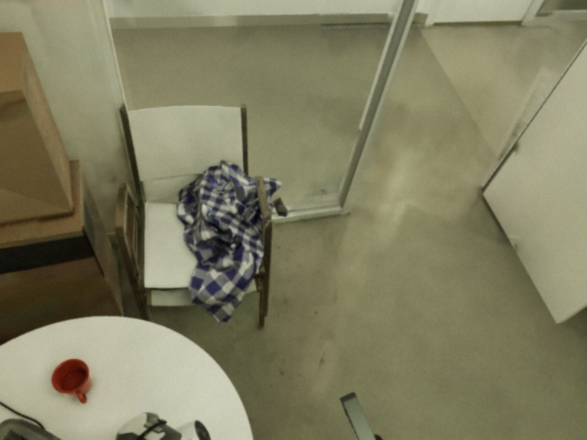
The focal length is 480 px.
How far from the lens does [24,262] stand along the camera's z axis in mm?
1694

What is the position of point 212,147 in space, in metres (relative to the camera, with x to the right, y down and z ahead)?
(-0.322, -0.289, 1.918)

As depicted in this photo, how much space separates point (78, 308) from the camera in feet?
6.759

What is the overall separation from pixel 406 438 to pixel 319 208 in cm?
125.2

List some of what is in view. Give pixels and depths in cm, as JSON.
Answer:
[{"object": "red mug", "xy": [71, 380], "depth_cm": 138.1}, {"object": "chair", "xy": [205, 137], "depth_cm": 189.0}]

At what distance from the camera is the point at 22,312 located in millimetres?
1947

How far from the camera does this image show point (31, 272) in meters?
1.752

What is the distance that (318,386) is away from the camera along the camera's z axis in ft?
7.186

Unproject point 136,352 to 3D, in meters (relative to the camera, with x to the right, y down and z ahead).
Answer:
(-0.466, 0.395, 1.449)

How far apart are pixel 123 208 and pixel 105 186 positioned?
48.5 cm

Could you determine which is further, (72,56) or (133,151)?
(133,151)

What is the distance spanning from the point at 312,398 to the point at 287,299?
1.625 ft

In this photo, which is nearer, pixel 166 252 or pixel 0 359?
pixel 0 359

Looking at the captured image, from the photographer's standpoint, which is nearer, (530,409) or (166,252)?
(166,252)

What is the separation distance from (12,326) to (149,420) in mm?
1311

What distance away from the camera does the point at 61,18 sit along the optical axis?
4.810 feet

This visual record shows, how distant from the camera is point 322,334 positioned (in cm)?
233.0

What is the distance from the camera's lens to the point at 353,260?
259.0 centimetres
